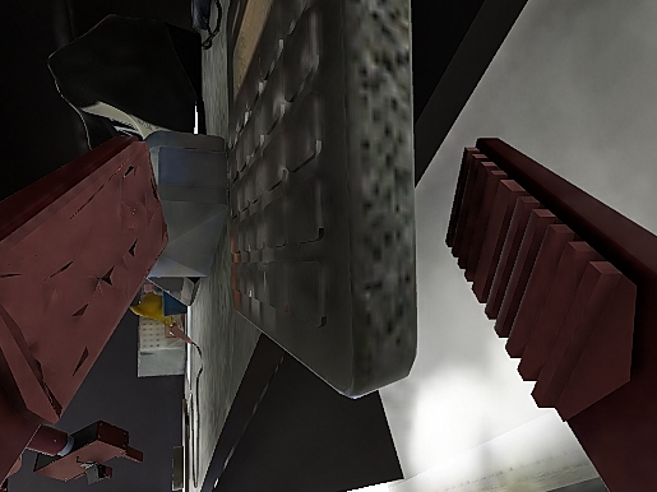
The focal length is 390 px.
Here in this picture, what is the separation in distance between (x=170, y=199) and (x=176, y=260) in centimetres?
13.2

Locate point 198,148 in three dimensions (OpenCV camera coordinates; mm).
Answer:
(-94, -70, 282)

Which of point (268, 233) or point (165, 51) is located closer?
point (268, 233)

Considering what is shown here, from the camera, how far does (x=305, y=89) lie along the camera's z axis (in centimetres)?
7.6

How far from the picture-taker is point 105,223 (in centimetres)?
5.6

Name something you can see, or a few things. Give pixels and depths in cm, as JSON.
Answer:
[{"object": "calculator", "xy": [310, 240], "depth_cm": 7.0}]

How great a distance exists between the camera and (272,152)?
9.4 cm

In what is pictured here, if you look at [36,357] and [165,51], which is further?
[165,51]

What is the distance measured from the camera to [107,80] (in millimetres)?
537

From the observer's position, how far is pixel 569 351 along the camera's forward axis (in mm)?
43

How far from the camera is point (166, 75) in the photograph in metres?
0.542

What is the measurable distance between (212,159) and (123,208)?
236 mm

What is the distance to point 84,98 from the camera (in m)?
0.563

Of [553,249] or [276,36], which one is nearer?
[553,249]

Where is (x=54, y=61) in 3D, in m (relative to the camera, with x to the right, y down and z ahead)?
(-0.359, -0.241, 0.510)

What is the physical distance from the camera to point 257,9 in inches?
4.61

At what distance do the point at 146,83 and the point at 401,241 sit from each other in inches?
23.44
